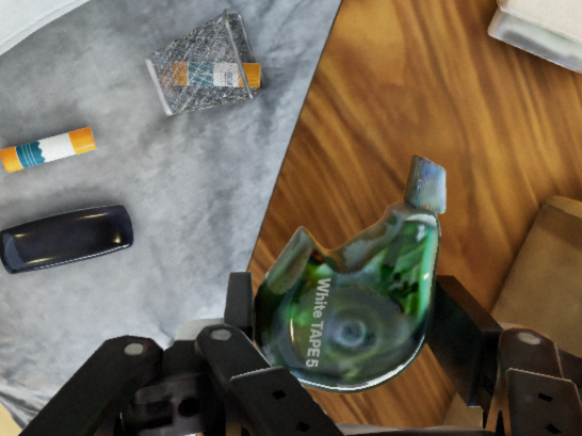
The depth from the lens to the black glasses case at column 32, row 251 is 61.8 cm.
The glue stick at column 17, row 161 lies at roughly 58.8 cm from the camera.
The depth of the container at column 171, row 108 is 62.6 cm.
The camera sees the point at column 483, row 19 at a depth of 19.7 cm.
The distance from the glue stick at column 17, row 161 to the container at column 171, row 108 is 18.4 cm.
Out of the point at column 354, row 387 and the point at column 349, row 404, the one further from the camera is the point at column 349, row 404.
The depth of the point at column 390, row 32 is 19.3 cm.
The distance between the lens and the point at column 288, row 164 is 20.1 cm.
